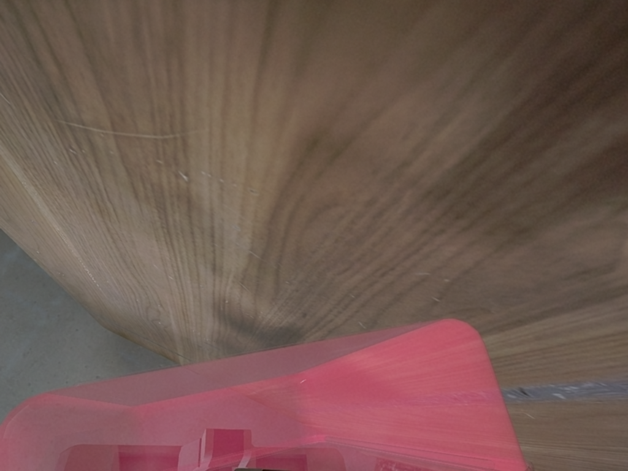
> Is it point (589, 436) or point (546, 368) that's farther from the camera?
Point (589, 436) is further.
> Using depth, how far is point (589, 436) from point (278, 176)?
About 10.7 inches apart.
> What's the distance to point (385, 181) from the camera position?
Roughly 5.8 inches.
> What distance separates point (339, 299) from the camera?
10.2 inches.
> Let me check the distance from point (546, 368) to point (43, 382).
About 44.8 inches, straight-line.
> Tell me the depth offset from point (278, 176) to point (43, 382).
Roughly 34.0 inches farther from the camera.
